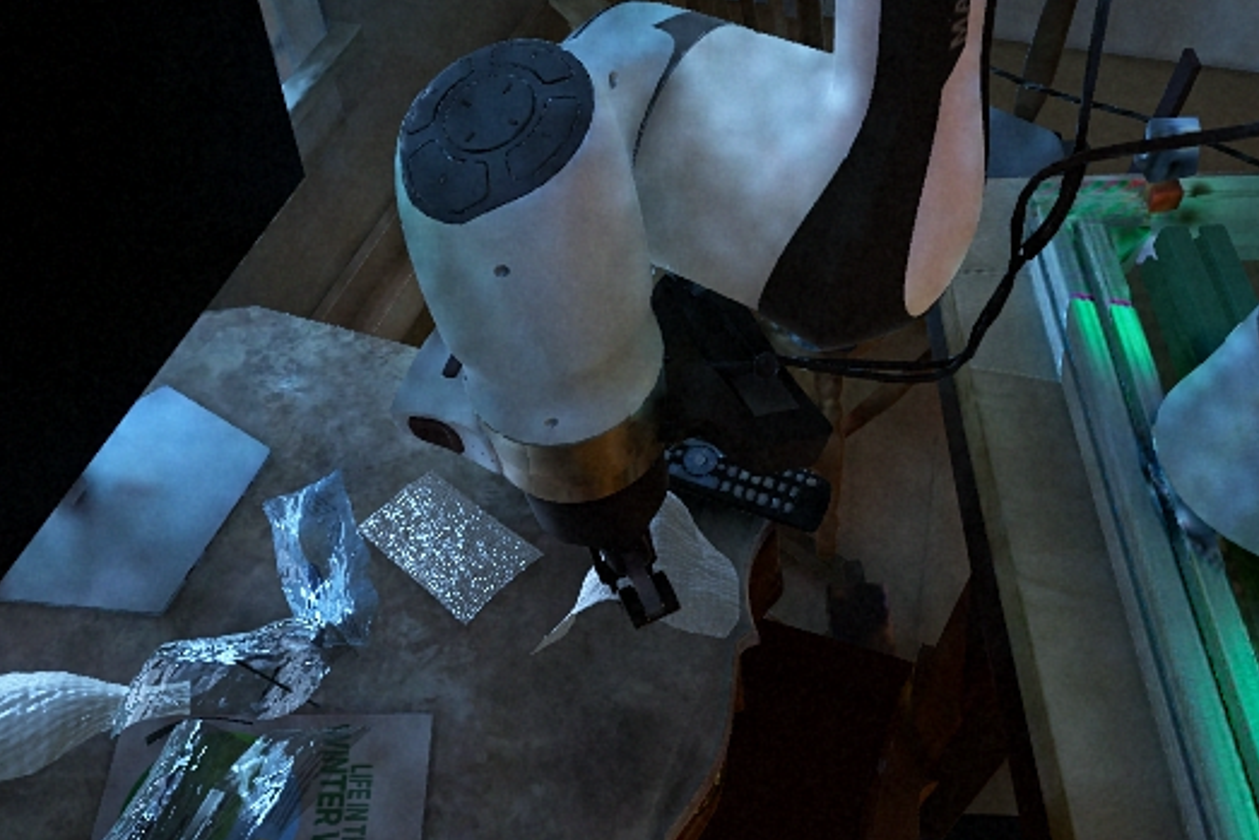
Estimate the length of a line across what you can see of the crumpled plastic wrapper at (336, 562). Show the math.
True size: about 7.4 cm
Opposite edges: (282, 581), (370, 552)
Apparent size = sqrt((370 - 282)^2 + (581 - 552)^2) = 93 px
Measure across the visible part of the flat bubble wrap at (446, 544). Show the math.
True size: about 7.8 cm
Opposite edges: (416, 579), (479, 508)
Apparent size = sqrt((479 - 416)^2 + (579 - 508)^2) = 95 px
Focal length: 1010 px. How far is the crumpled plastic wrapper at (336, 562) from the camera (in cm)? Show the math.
Distance = focal length * true size / apparent size = 1010 * 7.4 / 93 = 80.4 cm
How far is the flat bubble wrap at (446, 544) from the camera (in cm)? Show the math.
Distance = focal length * true size / apparent size = 1010 * 7.8 / 95 = 82.9 cm
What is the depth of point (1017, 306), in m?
0.676
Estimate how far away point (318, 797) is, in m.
0.691
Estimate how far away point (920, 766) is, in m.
0.818
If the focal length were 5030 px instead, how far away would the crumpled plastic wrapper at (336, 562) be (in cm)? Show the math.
Distance = focal length * true size / apparent size = 5030 * 7.4 / 93 = 400.2 cm
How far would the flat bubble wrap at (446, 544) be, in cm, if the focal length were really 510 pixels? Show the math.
Distance = focal length * true size / apparent size = 510 * 7.8 / 95 = 41.9 cm
